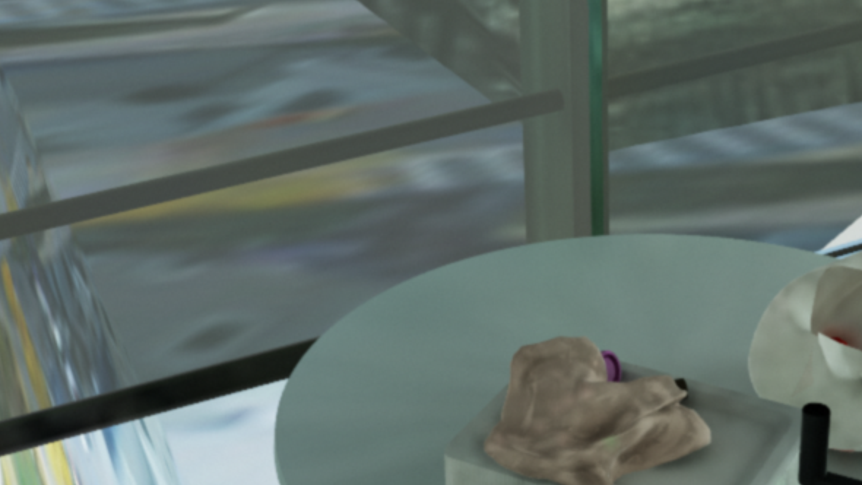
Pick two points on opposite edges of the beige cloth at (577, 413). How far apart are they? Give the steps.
Actual size: about 20.7 cm
Edge pixels: (508, 389), (689, 453)
Size in the image = sqrt((689 - 508)^2 + (453 - 389)^2) = 192 px
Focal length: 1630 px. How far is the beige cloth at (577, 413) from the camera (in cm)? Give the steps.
Distance from the camera = focal length * actual size / size in the image = 1630 * 20.7 / 192 = 175.7 cm
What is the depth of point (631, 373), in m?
1.90
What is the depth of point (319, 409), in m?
2.19
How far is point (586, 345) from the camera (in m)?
1.83
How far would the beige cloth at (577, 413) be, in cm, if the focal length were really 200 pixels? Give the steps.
Distance from the camera = focal length * actual size / size in the image = 200 * 20.7 / 192 = 21.6 cm
